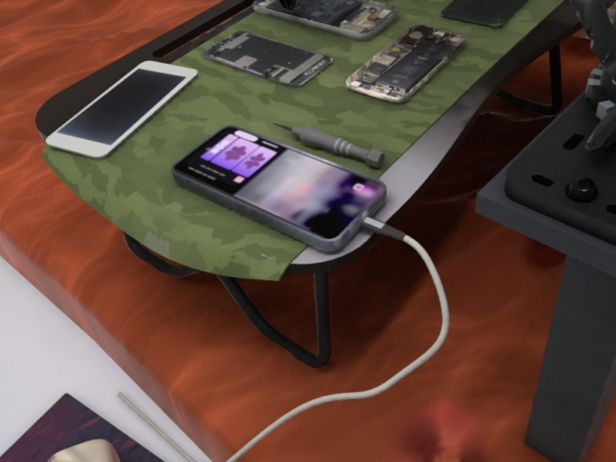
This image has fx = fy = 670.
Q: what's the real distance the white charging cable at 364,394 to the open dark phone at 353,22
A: 16.6 inches
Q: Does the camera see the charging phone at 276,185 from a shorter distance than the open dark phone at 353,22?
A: yes
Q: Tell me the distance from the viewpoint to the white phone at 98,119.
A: 25.4 inches
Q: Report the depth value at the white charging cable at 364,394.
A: 20.2 inches
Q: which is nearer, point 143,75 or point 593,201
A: point 593,201
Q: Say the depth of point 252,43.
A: 28.7 inches
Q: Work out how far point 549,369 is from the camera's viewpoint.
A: 19.5 inches
